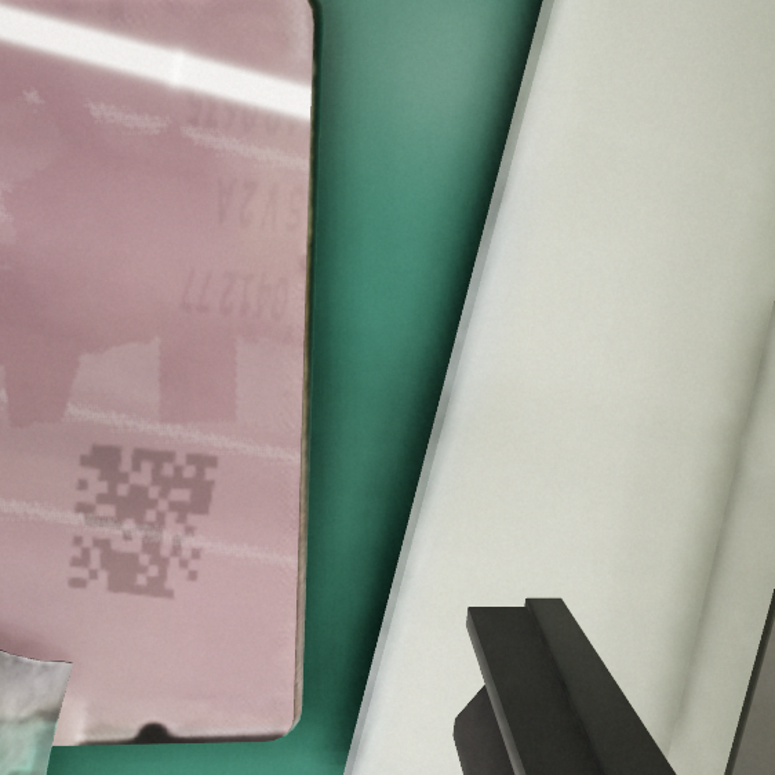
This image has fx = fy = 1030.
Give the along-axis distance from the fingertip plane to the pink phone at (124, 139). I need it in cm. 5.1 centimeters
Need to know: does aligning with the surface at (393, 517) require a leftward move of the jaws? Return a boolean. false
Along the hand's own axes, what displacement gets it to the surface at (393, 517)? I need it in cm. right 3.5 centimeters / down 1.4 centimeters / forward 6.1 centimeters
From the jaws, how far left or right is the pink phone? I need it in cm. left 1.3 centimeters
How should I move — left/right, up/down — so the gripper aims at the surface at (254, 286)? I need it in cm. right 0.7 centimeters / up 3.5 centimeters
